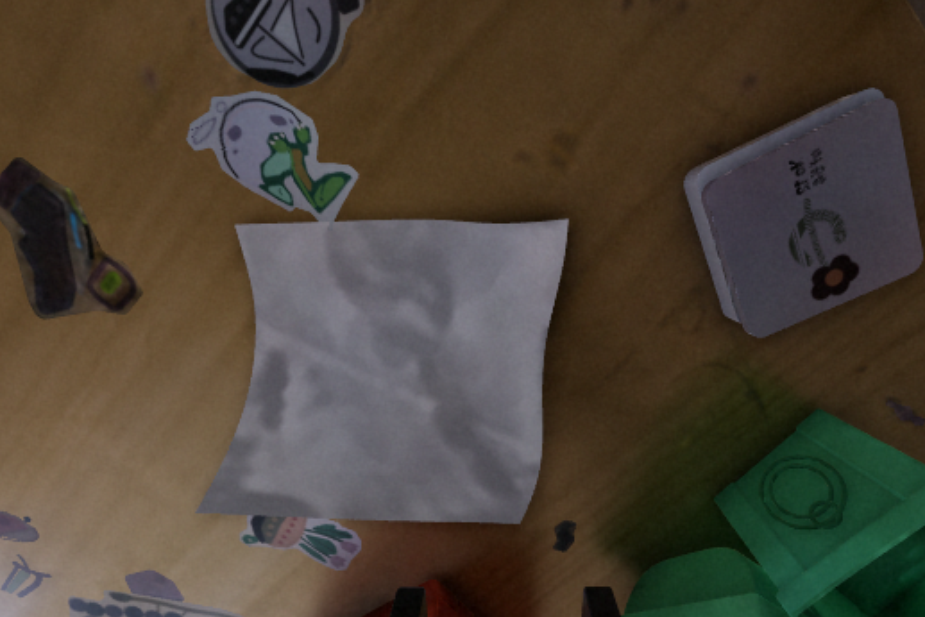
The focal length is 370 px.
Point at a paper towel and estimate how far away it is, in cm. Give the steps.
Position in the image: (448, 354)
Edge pixels: (254, 360), (541, 372)
Size in the image = sqrt((541 - 254)^2 + (372 - 360)^2) = 287 px
True size ≈ 13.4 cm
Depth = focal length * true size / size in the image = 370 * 13.4 / 287 = 17.3 cm
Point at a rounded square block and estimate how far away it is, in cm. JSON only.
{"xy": [861, 220], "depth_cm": 14.3}
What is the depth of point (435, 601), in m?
0.196
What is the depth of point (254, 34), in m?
0.138
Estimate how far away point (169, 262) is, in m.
0.162
